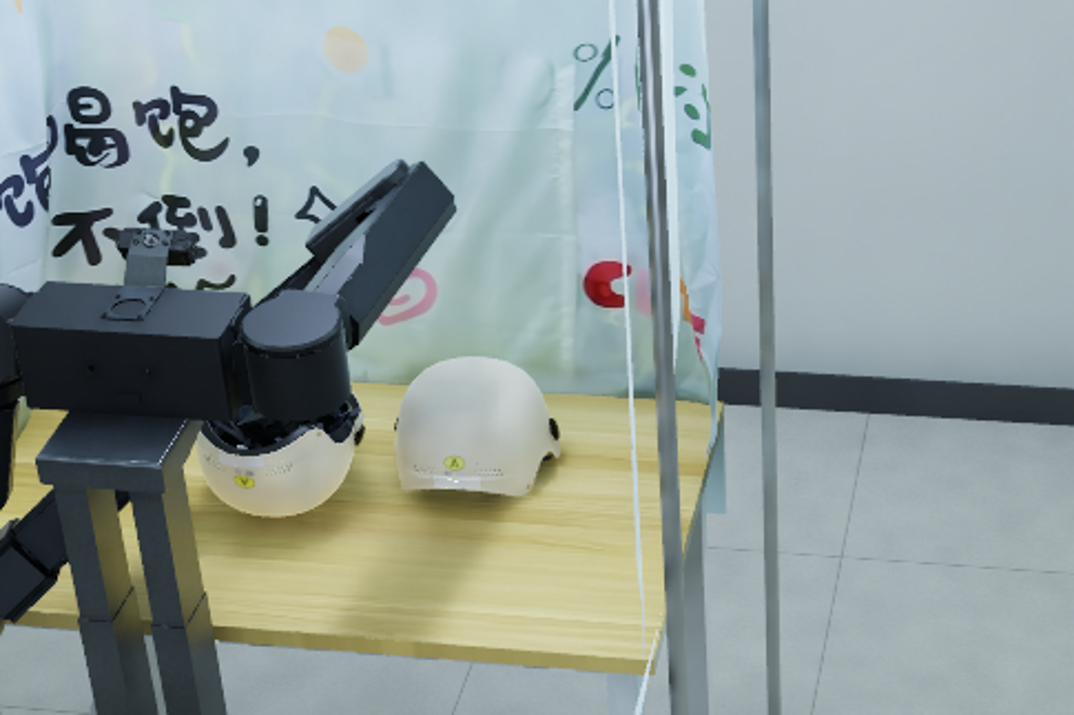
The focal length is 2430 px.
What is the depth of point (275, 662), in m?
4.232
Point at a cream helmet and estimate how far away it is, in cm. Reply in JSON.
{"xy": [466, 437], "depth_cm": 328.1}
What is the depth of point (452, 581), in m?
3.181
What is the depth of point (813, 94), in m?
4.515
